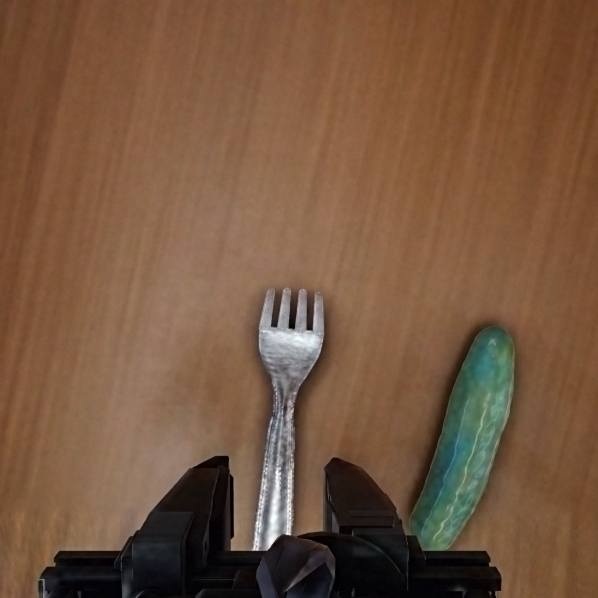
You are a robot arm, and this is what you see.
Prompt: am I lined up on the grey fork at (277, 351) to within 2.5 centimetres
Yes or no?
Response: no

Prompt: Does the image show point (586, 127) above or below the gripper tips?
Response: Point (586, 127) appears above the gripper tips in the image.

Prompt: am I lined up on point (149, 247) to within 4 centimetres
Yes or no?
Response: no

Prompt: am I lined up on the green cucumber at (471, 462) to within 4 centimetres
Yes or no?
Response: no

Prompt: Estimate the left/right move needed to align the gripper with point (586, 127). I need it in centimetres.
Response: 10.2 centimetres to the right.

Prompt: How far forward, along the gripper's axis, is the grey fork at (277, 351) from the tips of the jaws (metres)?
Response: Still 0.020 metres.

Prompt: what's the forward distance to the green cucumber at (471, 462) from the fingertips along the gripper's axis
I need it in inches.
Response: 0.3 inches.

